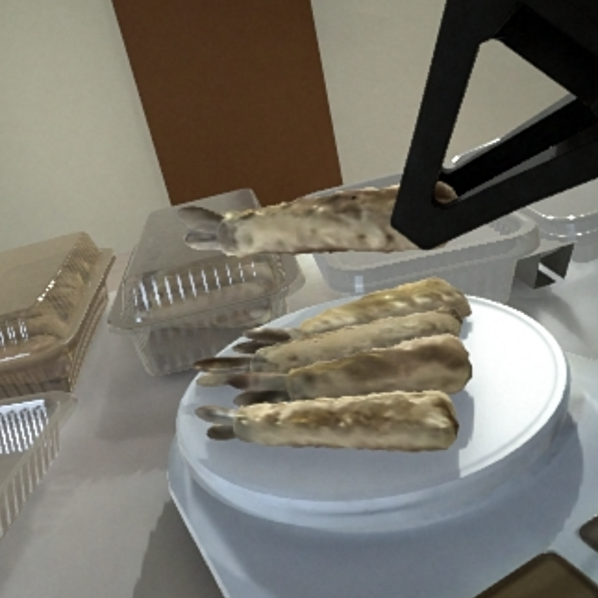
the spot at column 304, row 593 camera depth - 0.181 meters
measured distance the spot at column 471, row 184 to the spot at column 304, row 593 - 0.135 meters
the spot at column 384, row 313 depth value - 0.274 meters
the spot at column 443, row 32 or the spot at column 574, row 382 in front - the spot at column 443, row 32
est. distance the spot at column 574, row 382 to the spot at column 443, row 32 - 0.147 meters
range offset the spot at column 308, row 354 behind the spot at column 560, row 393 - 0.037 meters
depth of the spot at column 471, row 184 - 0.214 meters
